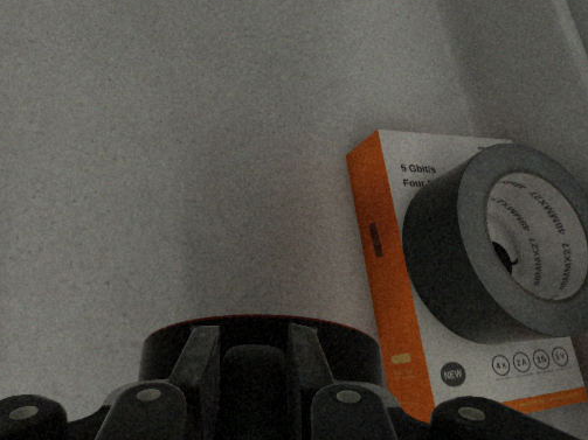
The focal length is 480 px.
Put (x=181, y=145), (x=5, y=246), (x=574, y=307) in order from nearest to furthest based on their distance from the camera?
(x=5, y=246) < (x=574, y=307) < (x=181, y=145)

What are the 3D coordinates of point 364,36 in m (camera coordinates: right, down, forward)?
(0.060, -0.158, 0.422)

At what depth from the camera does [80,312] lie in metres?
0.258

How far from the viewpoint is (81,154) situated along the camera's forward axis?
28.7 centimetres

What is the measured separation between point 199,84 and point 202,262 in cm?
12.9

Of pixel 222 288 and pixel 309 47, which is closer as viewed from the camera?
pixel 222 288

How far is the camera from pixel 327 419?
7.4 centimetres

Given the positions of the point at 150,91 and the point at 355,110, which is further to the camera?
the point at 355,110

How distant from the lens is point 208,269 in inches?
11.69

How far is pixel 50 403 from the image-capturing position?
75mm

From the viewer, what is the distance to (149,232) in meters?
0.289

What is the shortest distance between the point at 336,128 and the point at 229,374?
28.9 centimetres

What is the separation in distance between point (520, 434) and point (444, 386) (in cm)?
23.4

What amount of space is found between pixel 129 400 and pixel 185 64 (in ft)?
0.984

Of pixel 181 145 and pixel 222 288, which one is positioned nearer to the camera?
pixel 222 288

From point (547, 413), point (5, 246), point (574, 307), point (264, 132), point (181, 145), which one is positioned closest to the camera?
point (5, 246)

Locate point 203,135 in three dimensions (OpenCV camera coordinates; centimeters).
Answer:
(-6.1, -5.7, 32.6)

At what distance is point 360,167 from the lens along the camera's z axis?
0.352 m

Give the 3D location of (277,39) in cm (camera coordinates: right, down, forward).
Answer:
(-1.3, -14.2, 38.1)

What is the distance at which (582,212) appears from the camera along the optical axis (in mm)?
311

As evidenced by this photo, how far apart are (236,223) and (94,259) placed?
0.091 meters

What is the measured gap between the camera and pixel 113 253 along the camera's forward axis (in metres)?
0.276

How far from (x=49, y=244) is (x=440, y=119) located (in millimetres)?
325
